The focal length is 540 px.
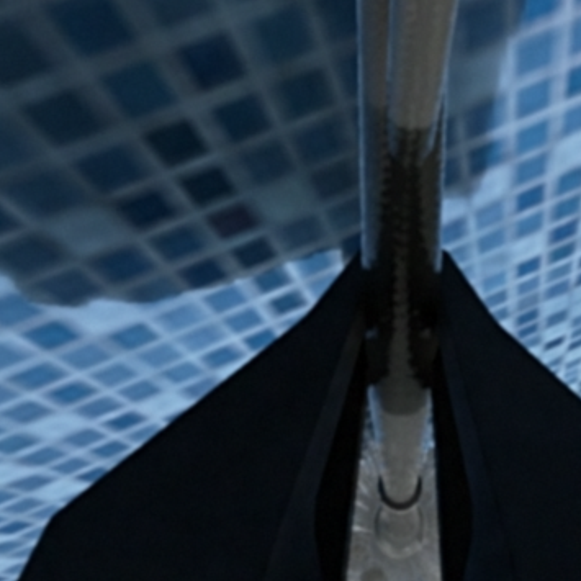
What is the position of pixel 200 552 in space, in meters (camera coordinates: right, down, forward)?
(-0.006, 0.019, 0.046)

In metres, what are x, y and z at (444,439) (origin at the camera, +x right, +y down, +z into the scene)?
(0.029, 0.026, 0.096)

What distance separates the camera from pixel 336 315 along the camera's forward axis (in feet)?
0.268

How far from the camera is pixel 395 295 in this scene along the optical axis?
8.2 cm

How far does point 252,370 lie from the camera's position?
69 mm

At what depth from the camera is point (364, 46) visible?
5.3 centimetres

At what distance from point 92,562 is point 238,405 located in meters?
0.020

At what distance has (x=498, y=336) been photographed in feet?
0.236

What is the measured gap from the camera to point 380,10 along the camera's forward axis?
4.8cm

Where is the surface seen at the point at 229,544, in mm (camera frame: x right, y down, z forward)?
(-3, 19, 47)

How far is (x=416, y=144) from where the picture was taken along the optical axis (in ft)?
0.189

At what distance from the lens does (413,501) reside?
170mm

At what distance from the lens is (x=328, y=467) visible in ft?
0.323
